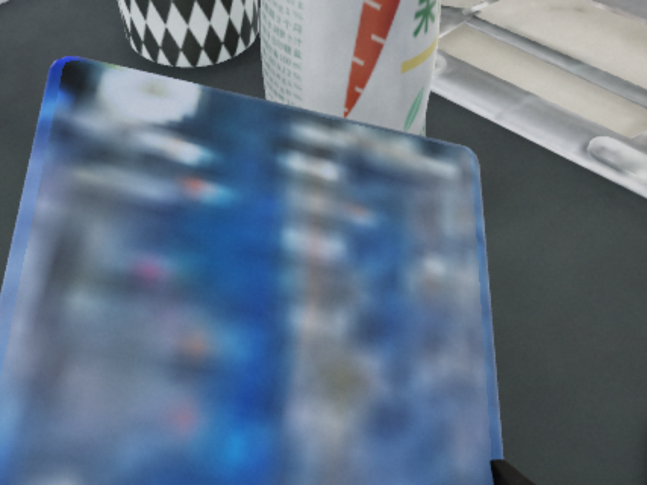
nearest to cam (the surface at (337, 178)|the surface at (235, 320)) ... the surface at (235, 320)
deeper of the surface at (205, 129) and the surface at (641, 449) ... the surface at (641, 449)
farthest of the surface at (62, 432) and the surface at (476, 355) ... the surface at (476, 355)
the surface at (96, 29) z-depth ... 375 millimeters
